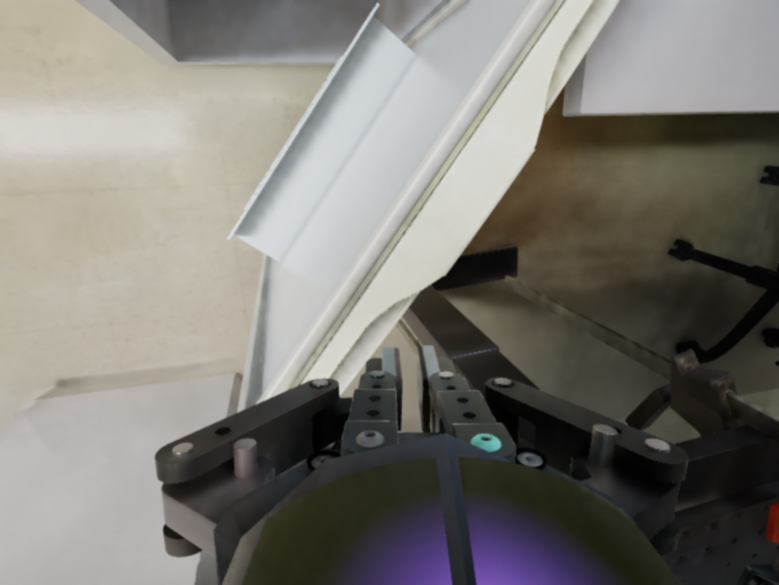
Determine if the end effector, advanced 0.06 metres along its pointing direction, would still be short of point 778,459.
yes
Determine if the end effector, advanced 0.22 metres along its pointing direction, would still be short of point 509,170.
no
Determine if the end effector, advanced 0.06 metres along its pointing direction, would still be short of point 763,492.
yes
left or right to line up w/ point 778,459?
right
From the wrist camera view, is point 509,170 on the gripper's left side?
no
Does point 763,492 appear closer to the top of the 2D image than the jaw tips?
no
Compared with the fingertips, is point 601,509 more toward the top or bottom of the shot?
bottom
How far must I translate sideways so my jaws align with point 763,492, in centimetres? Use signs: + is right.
+28.4
